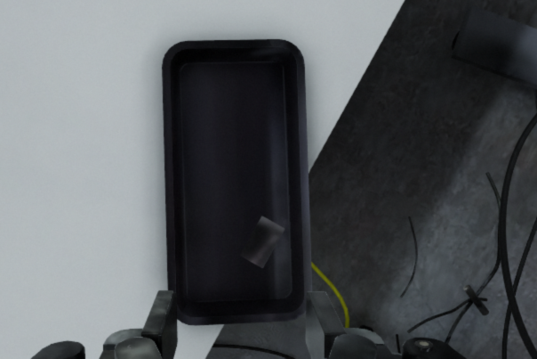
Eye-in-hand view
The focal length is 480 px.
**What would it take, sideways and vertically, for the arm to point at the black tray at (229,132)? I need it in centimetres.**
Left: 0.7 cm, up: 6.0 cm

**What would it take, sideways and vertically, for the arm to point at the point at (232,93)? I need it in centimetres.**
Left: 0.5 cm, up: 9.5 cm

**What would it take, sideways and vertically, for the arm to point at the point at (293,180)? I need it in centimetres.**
Right: 4.8 cm, up: 2.0 cm

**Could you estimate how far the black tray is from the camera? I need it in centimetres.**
42.4 cm

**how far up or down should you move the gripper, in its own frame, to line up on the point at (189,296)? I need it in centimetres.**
Down: 8.2 cm

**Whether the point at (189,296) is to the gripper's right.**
Nope

